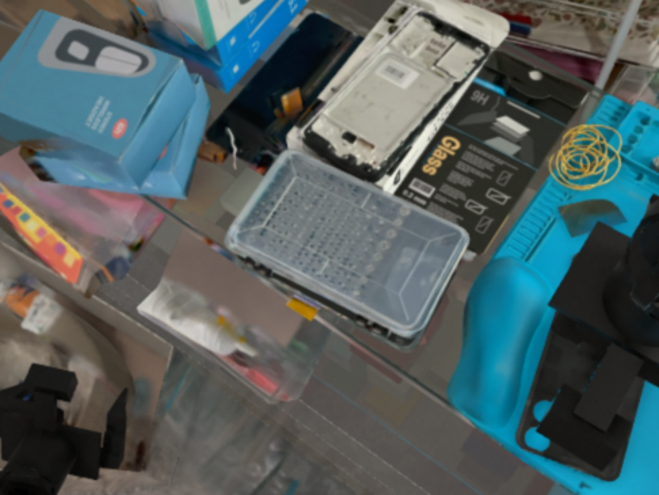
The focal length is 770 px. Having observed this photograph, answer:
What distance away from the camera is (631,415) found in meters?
0.550

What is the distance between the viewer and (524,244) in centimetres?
61.5

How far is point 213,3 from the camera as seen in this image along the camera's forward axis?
1.993 feet

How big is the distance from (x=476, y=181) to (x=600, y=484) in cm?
25.3

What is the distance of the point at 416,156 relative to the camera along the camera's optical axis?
64.4cm

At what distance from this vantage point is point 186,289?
836 mm

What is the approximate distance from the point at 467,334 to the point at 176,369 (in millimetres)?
1240

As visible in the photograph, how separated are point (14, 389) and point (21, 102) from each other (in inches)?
13.81

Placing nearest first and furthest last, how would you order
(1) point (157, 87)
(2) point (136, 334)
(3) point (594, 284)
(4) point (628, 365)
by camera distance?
1. (4) point (628, 365)
2. (3) point (594, 284)
3. (1) point (157, 87)
4. (2) point (136, 334)

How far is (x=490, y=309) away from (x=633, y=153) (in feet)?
0.637

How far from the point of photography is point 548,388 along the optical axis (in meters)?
0.563

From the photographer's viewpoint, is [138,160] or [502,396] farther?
[138,160]

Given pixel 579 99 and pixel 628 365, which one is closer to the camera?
pixel 628 365

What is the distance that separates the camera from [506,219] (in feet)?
2.031

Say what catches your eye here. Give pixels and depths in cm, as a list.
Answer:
- black glass protector box (511,128): 65.1 cm
- light blue product box (82,79): 59.6 cm
- blue product boxes (267,35): 70.8 cm
- plastic organizer box (357,244): 56.9 cm

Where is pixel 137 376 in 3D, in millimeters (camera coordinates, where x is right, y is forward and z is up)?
(-485, 1933, -326)

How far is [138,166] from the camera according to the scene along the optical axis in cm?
59.7

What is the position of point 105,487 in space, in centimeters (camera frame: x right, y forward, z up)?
(-51.8, 176.1, -55.4)
